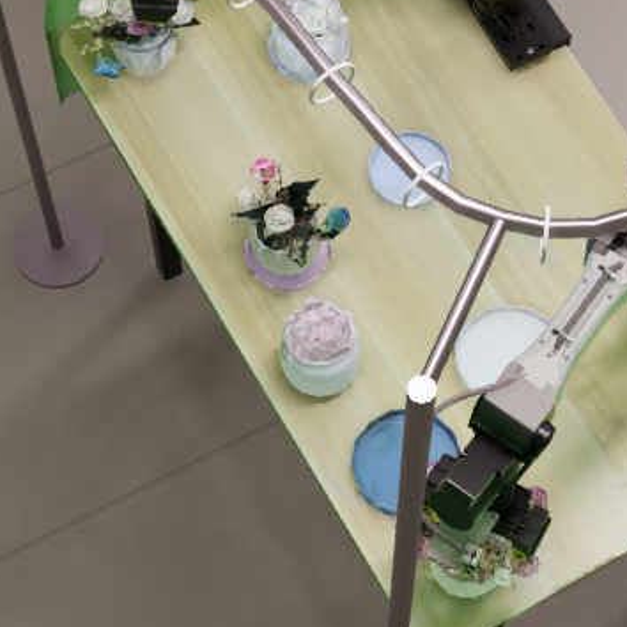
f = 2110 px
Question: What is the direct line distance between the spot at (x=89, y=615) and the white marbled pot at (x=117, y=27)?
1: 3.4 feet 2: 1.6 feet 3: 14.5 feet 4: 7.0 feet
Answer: 1: 3.4 feet

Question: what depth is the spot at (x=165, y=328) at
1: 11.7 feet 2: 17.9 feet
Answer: 1: 11.7 feet

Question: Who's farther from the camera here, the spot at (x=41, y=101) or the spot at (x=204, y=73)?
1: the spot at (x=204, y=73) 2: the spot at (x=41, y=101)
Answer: 2: the spot at (x=41, y=101)

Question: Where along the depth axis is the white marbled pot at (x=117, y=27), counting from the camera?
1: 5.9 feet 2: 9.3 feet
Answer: 2: 9.3 feet

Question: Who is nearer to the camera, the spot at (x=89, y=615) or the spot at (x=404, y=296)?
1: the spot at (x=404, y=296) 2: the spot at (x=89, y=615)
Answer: 1: the spot at (x=404, y=296)

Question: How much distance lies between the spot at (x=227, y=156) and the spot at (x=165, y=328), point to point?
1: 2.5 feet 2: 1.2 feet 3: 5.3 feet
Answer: 1: 2.5 feet

